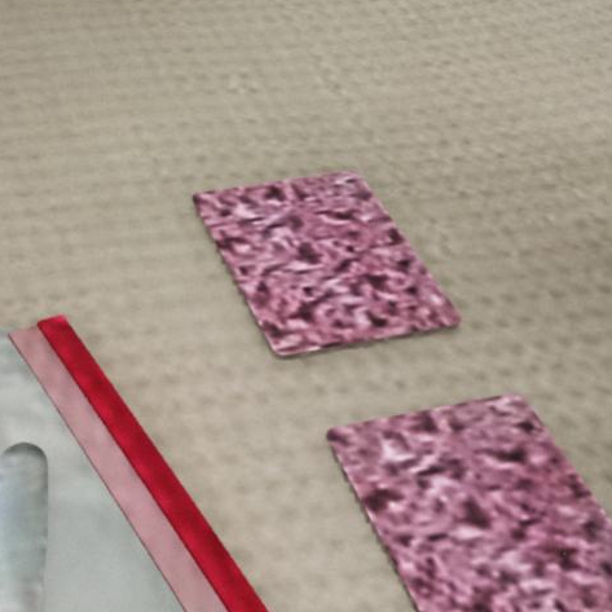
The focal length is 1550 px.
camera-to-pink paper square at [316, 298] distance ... 45.8 centimetres
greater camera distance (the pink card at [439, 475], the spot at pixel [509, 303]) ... the spot at pixel [509, 303]
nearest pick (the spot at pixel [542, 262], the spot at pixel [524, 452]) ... the spot at pixel [524, 452]
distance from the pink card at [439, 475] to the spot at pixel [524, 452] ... 2.6 centimetres
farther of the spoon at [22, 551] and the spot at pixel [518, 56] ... the spot at pixel [518, 56]
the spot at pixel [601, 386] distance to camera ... 43.7 centimetres
